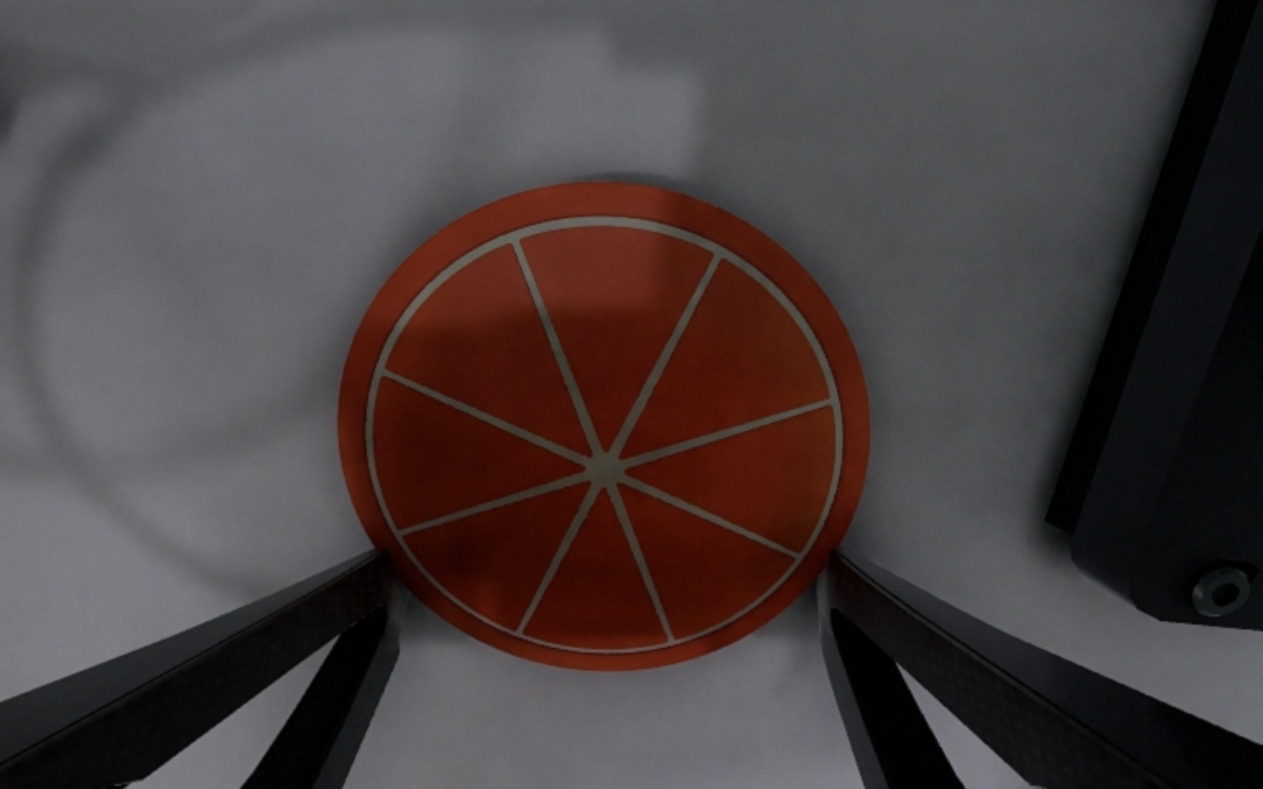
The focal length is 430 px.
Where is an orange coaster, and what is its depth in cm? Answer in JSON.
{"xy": [532, 405], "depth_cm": 7.7}
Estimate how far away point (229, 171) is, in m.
0.077
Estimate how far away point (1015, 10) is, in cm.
7.3
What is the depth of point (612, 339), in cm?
7.4
